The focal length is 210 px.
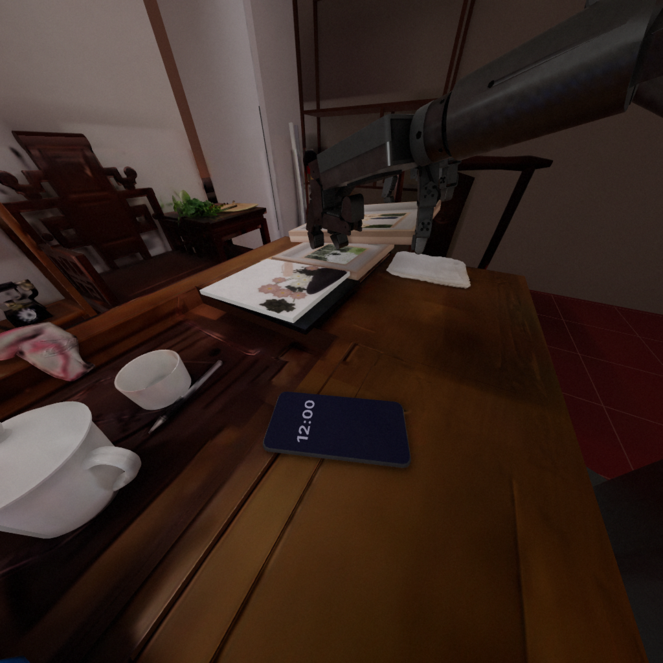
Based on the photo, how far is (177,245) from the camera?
1366mm

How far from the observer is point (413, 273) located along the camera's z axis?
0.532 m

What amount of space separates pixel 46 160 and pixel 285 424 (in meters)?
1.506

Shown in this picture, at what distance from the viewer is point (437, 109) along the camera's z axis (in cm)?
16.6

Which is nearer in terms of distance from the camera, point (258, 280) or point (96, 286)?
point (258, 280)

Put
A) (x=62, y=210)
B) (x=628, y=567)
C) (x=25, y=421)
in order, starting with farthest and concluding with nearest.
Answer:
(x=62, y=210) > (x=628, y=567) > (x=25, y=421)

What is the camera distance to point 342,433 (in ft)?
0.756

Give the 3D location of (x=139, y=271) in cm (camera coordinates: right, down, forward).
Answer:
(-101.8, -31.7, 113.3)

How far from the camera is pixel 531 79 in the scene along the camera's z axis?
12.3cm

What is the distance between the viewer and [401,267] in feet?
1.816

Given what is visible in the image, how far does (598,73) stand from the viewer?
10.8cm

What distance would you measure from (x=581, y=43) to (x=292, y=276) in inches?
16.74

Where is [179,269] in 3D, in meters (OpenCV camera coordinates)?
(-0.824, -0.337, 1.155)

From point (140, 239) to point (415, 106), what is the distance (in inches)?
78.66

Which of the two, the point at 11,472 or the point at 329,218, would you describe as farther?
the point at 329,218

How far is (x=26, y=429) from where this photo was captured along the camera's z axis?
0.563 feet

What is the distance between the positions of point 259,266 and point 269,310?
0.230 meters
